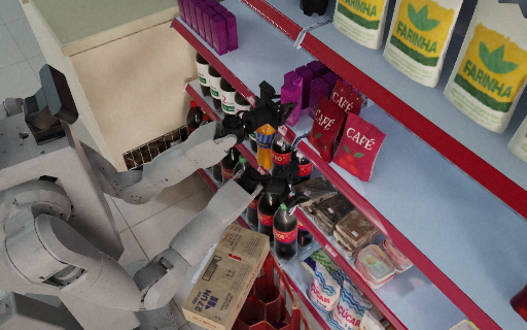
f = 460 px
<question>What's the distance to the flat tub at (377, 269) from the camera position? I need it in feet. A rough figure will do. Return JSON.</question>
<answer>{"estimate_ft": 5}</answer>
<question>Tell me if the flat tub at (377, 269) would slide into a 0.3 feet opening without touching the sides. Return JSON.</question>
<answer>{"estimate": false}</answer>
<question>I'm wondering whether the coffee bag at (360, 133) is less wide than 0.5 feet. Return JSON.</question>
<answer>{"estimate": true}</answer>
